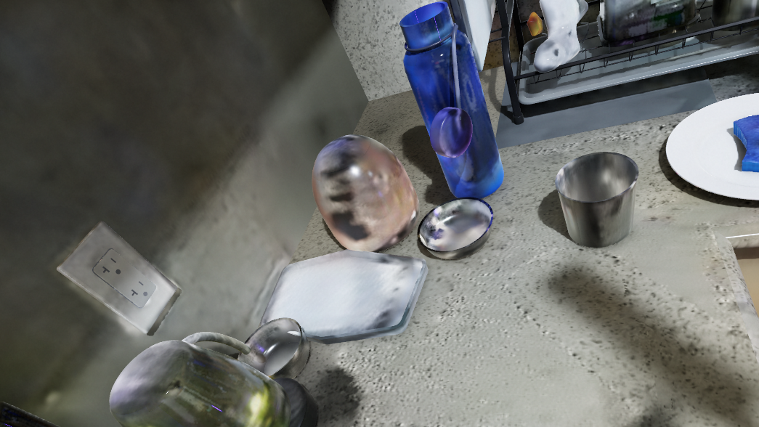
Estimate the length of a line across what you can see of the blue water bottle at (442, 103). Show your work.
Real size ~ 9.1 cm
Edge pixels: (419, 110), (483, 93)
Size in pixels = sqrt((483 - 419)**2 + (110 - 93)**2) = 66 px
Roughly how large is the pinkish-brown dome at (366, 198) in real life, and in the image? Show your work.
Real size ~ 17.8 cm
Edge pixels: (334, 139), (392, 246)
Size in pixels = sqrt((392 - 334)**2 + (246 - 139)**2) = 122 px
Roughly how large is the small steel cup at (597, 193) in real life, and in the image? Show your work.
Real size ~ 11.9 cm
Edge pixels: (597, 152), (597, 247)
Size in pixels = 247 - 152 = 95 px
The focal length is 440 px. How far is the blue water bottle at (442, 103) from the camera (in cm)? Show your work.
Distance from the camera = focal length * real size / size in pixels = 440 * 9.1 / 66 = 60.7 cm
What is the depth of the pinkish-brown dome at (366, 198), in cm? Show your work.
Distance from the camera = focal length * real size / size in pixels = 440 * 17.8 / 122 = 64.2 cm
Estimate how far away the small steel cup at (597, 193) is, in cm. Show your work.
Distance from the camera = focal length * real size / size in pixels = 440 * 11.9 / 95 = 55.1 cm
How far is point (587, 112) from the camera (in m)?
0.760
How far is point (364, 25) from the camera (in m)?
0.977
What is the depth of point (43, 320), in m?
0.425
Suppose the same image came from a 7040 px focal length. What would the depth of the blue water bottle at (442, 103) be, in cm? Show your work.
Distance from the camera = focal length * real size / size in pixels = 7040 * 9.1 / 66 = 970.7 cm
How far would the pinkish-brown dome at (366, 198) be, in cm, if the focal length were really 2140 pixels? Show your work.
Distance from the camera = focal length * real size / size in pixels = 2140 * 17.8 / 122 = 312.2 cm
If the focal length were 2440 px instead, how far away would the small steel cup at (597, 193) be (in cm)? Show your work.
Distance from the camera = focal length * real size / size in pixels = 2440 * 11.9 / 95 = 305.6 cm
